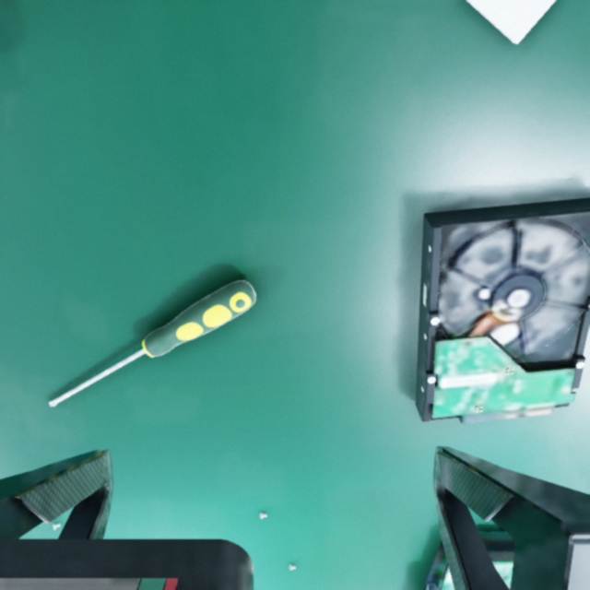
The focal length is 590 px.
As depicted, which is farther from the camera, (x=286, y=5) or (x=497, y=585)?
(x=286, y=5)

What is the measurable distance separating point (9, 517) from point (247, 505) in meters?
0.359

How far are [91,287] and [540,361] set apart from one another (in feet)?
0.929

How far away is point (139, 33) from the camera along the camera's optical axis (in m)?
0.286

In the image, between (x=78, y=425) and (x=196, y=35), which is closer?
(x=196, y=35)

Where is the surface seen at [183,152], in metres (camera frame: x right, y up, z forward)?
(-0.059, 0.076, 0.316)

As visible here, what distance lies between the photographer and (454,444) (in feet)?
1.447

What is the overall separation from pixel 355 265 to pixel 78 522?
23.2cm

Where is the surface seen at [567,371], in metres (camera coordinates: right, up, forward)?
(0.173, -0.049, 0.378)

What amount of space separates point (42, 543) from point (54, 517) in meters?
0.040

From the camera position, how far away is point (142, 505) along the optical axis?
450 millimetres

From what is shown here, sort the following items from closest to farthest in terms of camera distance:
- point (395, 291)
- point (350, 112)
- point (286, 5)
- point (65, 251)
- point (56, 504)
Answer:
point (56, 504)
point (286, 5)
point (350, 112)
point (65, 251)
point (395, 291)

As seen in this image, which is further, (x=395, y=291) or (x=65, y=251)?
(x=395, y=291)

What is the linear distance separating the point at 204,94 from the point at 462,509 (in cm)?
23.1

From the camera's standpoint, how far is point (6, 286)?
0.349m

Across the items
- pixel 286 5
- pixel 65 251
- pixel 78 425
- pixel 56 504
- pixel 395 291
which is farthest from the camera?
pixel 78 425

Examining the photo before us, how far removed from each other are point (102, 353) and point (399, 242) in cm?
19.8

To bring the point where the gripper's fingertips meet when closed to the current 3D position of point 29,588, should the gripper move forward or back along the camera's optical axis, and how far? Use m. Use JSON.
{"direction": "back", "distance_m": 0.092}

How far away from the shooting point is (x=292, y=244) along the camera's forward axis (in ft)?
1.143

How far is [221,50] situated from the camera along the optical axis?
29.2cm

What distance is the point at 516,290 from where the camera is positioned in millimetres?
345

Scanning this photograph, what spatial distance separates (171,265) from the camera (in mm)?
349

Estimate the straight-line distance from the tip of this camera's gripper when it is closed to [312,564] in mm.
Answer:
366

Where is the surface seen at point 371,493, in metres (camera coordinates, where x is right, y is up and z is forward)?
(0.059, -0.154, 0.461)

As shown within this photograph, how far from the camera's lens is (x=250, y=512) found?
46.2 cm

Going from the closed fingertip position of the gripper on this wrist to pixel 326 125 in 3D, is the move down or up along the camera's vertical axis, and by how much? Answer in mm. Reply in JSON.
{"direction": "up", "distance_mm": 143}

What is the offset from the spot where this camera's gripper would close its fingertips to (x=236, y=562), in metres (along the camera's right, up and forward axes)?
(-0.003, 0.011, -0.084)
